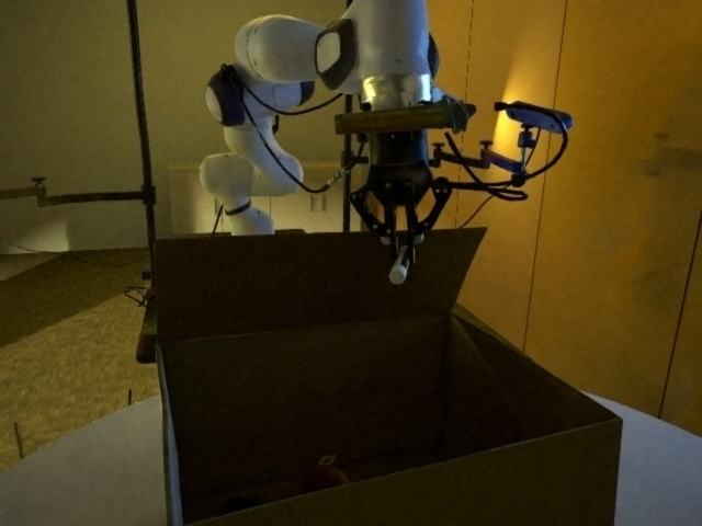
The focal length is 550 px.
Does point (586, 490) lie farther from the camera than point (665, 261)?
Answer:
No.
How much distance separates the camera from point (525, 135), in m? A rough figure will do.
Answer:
1.1 m.
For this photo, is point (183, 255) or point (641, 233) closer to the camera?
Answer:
Point (183, 255).
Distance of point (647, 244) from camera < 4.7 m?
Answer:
Yes.
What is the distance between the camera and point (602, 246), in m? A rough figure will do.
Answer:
2.3 m.
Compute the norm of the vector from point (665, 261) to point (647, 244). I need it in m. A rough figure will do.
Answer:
0.1 m.
